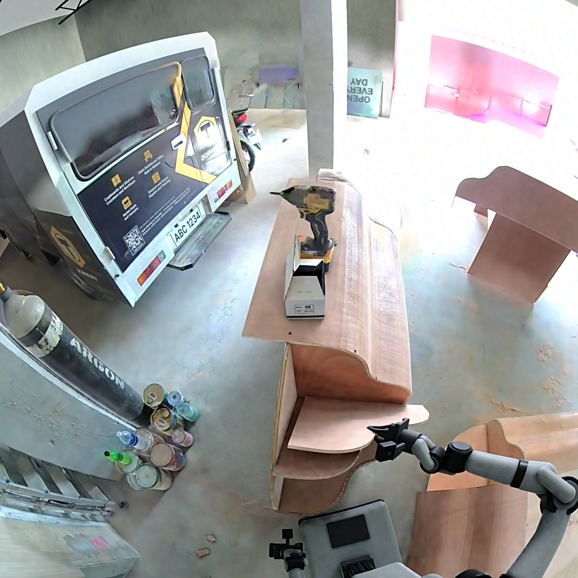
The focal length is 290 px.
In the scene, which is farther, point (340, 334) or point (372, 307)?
point (372, 307)

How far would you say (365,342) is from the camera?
0.722m

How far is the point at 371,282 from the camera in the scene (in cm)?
96.7

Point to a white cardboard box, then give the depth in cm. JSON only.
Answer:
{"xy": [310, 295], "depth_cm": 63.8}

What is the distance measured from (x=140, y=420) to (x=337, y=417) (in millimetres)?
1470

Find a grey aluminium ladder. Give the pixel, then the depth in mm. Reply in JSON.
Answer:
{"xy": [22, 461], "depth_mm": 846}

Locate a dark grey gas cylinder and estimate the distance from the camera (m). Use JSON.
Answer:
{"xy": [80, 374], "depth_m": 1.092}

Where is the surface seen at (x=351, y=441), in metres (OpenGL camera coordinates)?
(0.146, -0.357, -0.597)

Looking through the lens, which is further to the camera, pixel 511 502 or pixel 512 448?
pixel 512 448

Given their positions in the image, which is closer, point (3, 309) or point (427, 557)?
point (3, 309)

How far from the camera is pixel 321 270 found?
0.745 m

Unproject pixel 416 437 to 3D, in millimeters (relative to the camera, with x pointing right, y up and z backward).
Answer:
(301, -352, -571)

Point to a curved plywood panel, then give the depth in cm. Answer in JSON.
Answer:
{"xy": [338, 420], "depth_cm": 73.1}

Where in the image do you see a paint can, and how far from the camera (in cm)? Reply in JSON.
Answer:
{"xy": [156, 420], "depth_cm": 152.5}

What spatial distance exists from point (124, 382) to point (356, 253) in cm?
148.4

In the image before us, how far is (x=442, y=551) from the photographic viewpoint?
840 millimetres

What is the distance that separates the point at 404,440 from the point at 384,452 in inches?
3.16

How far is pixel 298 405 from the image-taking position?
35.73 inches

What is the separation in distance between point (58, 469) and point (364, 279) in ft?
6.304

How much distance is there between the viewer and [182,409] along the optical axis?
1603mm

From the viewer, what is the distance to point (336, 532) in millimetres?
1071

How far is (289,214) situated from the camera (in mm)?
970
